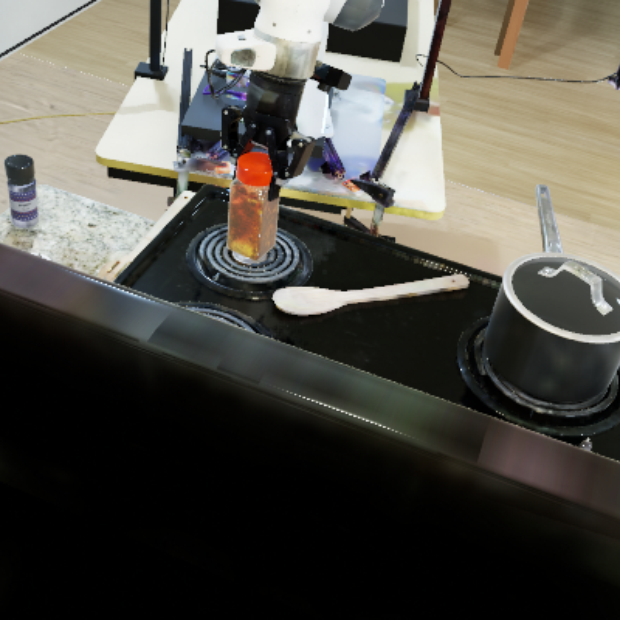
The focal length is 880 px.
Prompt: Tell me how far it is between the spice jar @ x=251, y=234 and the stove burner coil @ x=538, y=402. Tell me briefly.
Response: Looks like 17.8 inches.

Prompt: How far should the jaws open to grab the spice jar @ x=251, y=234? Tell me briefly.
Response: 2.8 inches or so.

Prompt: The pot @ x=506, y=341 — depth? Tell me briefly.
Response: Roughly 43.8 inches from the viewpoint.

